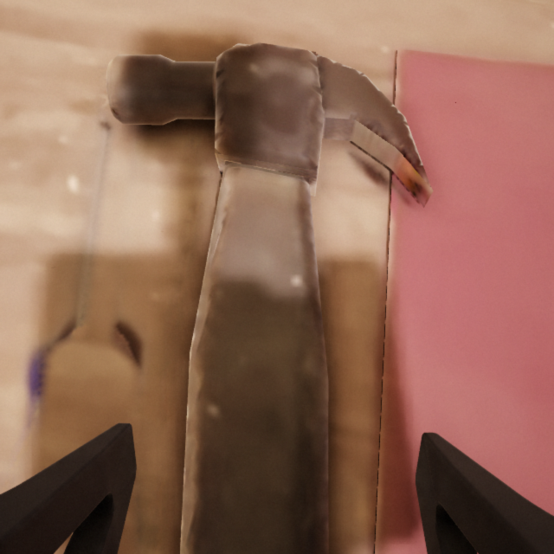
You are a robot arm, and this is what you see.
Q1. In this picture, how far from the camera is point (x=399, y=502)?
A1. Approximately 147 mm.

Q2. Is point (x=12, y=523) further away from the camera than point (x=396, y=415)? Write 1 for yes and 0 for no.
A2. 0

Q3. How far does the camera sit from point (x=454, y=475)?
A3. Approximately 89 mm.

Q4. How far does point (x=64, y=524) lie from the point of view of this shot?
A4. Approximately 79 mm.

